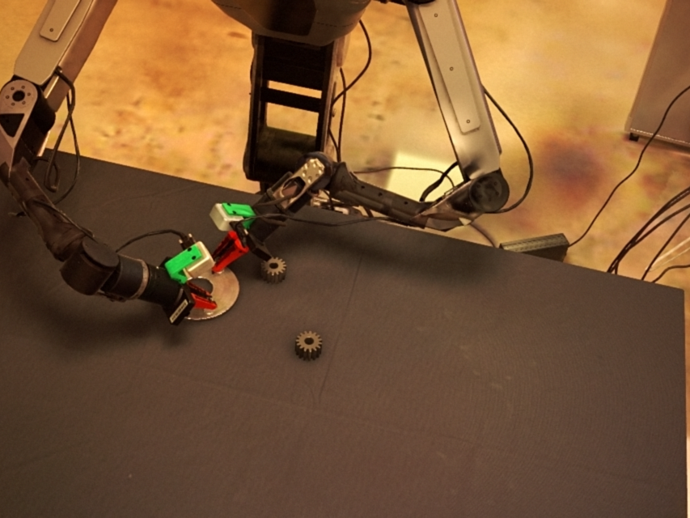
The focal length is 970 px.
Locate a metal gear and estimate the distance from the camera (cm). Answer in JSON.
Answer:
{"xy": [311, 343], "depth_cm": 155.5}

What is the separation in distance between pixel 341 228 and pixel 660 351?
58.7cm

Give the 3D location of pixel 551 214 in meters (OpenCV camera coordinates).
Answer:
(0.680, -0.148, 3.220)

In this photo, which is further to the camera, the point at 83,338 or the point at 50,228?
the point at 83,338

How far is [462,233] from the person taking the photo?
3.11 metres

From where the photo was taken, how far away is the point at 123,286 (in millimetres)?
1419

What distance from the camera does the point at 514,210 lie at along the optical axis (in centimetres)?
321.8

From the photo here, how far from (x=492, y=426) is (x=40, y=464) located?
0.67 metres

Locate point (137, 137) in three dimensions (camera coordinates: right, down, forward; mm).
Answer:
(-704, -414, 3308)

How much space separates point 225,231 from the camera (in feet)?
5.69

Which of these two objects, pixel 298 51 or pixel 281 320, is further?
pixel 298 51

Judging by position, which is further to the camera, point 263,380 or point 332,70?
point 332,70

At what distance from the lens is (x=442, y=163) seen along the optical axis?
132.17 inches

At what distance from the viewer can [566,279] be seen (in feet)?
5.67

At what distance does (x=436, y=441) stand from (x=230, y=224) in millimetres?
466

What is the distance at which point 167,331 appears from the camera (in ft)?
5.12

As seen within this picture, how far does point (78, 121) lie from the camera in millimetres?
3338

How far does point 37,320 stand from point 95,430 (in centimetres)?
24.0
